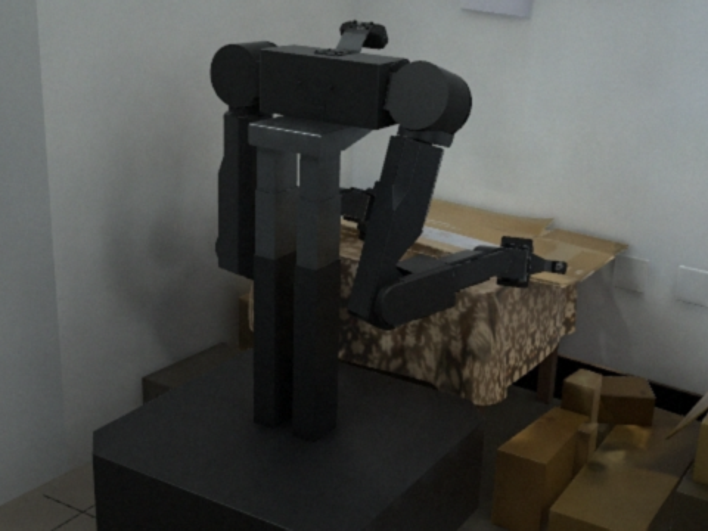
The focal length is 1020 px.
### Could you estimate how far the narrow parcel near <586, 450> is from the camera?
2.17 m

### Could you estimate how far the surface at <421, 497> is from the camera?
1.87 m

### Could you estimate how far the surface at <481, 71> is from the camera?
2.62 m

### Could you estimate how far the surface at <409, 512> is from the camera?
1.84 m

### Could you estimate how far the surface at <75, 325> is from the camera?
2.24 m

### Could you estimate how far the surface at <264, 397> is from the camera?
2.00 m

